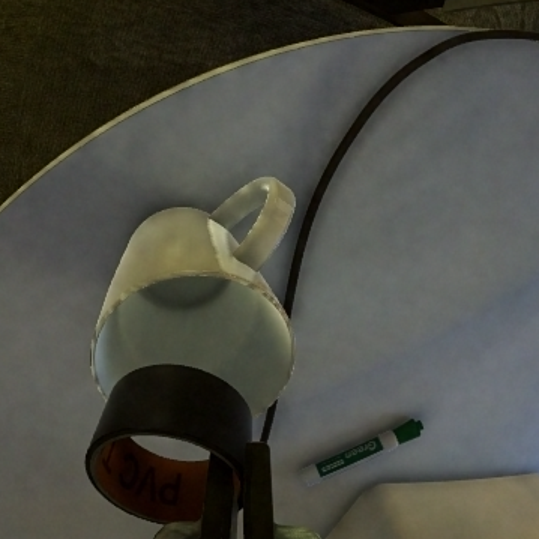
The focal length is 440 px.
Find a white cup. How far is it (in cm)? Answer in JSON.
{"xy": [194, 302], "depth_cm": 26.5}
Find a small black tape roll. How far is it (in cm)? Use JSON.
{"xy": [153, 493], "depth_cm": 12.8}
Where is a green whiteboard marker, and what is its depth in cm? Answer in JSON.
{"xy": [367, 449], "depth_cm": 35.7}
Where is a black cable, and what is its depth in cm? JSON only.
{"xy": [509, 33], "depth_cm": 21.3}
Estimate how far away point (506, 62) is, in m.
0.244
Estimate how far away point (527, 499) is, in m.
0.438
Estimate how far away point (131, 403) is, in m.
0.110
